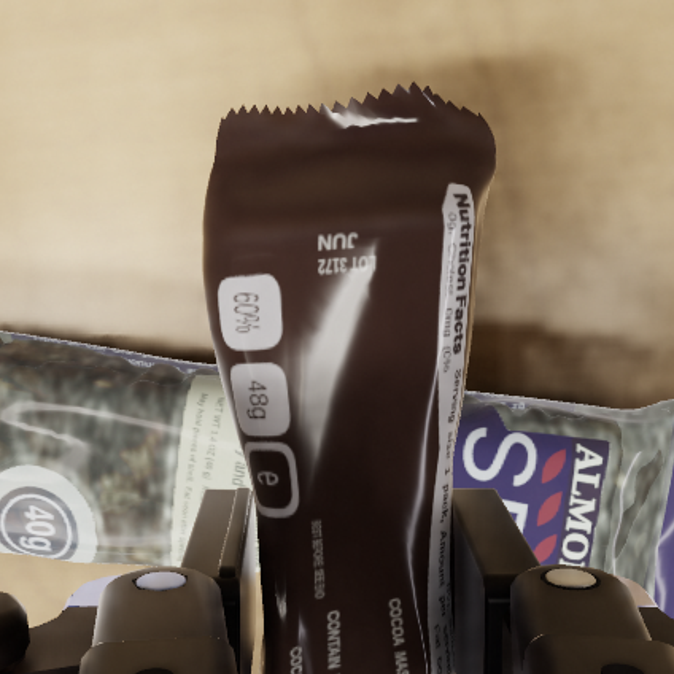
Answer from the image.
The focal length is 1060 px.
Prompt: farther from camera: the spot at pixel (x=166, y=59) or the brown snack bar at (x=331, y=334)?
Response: the spot at pixel (x=166, y=59)

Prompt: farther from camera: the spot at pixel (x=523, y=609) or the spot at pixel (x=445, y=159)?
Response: the spot at pixel (x=445, y=159)

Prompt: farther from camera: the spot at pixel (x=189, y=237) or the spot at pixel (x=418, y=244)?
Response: the spot at pixel (x=189, y=237)

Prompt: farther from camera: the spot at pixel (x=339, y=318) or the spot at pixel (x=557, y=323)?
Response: the spot at pixel (x=557, y=323)

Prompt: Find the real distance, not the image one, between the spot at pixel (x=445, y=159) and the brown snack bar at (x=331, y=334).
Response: 2.6cm

